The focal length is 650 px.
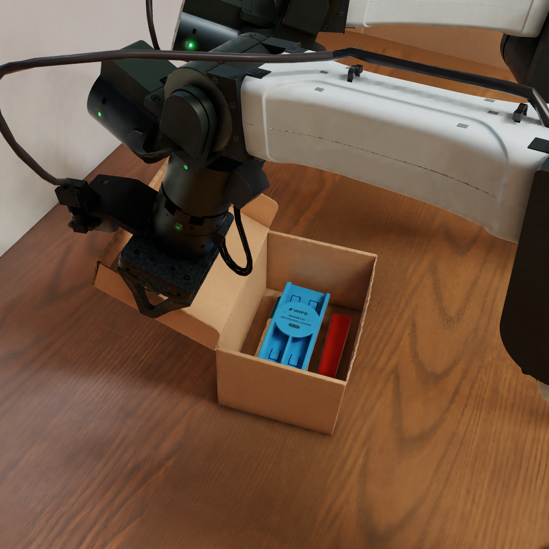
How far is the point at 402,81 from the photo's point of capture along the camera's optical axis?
0.366 m

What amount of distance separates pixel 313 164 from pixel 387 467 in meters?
0.404

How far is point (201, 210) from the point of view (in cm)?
48.4

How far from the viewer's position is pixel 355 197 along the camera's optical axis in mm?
990

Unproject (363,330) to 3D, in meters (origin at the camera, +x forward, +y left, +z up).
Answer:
(0.804, -0.110, -0.070)

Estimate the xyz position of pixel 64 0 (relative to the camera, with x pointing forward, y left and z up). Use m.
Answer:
(0.820, 0.266, 0.347)

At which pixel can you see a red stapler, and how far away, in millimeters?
(342, 331), 754 millimeters

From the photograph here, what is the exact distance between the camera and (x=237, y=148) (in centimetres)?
40.8

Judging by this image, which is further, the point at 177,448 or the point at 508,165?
the point at 177,448

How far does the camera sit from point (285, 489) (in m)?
0.653

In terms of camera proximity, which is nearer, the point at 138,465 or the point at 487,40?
the point at 138,465

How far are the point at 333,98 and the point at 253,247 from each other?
1.309 feet

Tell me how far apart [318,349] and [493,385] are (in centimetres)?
20.8

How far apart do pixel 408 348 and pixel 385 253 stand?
0.167 metres

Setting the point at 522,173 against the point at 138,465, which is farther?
the point at 138,465

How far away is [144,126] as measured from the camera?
0.469m

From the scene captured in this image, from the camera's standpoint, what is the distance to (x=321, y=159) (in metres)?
0.382

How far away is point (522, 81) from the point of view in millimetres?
621
